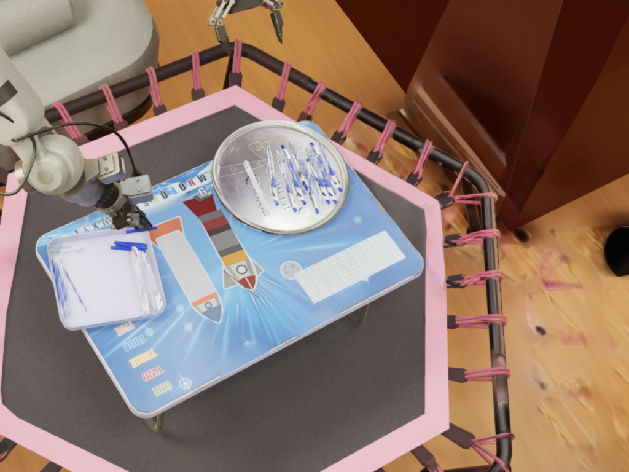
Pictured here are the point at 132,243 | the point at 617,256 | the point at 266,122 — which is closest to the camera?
the point at 132,243

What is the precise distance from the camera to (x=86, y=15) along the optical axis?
3.050m

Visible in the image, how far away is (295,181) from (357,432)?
0.491m

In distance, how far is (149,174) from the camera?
9.397 ft

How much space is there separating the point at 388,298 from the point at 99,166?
767 mm

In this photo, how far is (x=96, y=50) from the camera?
9.861 ft

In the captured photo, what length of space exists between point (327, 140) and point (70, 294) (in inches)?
23.35

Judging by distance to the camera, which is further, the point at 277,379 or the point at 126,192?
the point at 277,379

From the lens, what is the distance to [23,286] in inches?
106.01

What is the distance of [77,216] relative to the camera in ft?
9.185

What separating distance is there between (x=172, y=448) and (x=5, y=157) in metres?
0.782

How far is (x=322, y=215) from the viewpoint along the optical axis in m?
2.609

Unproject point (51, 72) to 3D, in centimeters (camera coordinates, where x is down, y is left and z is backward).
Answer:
(-34.8, 56.0, -295.6)

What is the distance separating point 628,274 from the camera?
323.4cm

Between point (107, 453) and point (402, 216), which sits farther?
point (402, 216)

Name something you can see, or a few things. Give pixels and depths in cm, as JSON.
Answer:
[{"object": "pen", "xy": [292, 176], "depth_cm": 263.5}, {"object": "square white tray", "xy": [114, 292], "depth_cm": 246.0}]

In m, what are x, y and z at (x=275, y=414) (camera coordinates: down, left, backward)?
(0.343, 0.075, -2.665)

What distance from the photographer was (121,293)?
8.072 ft
